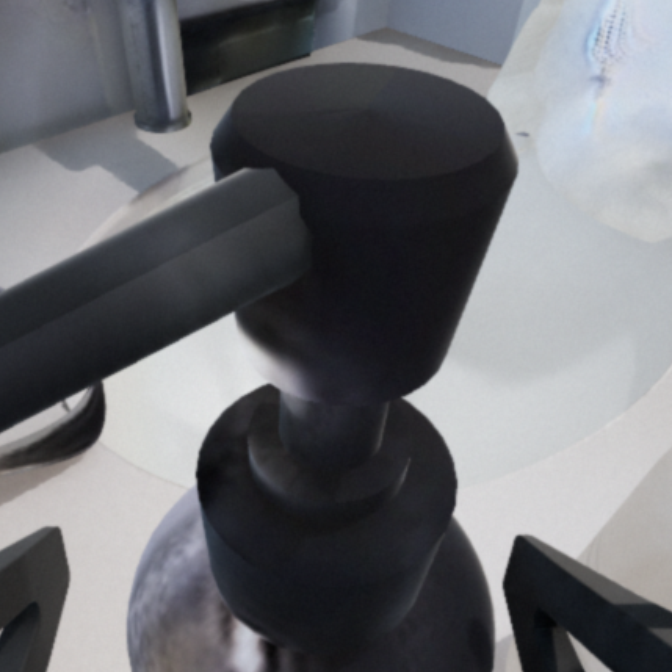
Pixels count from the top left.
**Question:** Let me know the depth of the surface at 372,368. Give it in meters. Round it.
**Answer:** 0.04 meters, roughly.

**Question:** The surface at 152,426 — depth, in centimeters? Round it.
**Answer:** The depth is 36 centimeters.

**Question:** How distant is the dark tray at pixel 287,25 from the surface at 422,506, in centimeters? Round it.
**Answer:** I get 55 centimeters.

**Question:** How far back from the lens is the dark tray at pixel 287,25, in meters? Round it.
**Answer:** Looks like 0.54 meters.

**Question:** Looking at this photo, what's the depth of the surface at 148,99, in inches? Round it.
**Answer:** The camera is 17 inches from the surface at 148,99.

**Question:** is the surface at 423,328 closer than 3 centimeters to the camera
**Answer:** Nope.

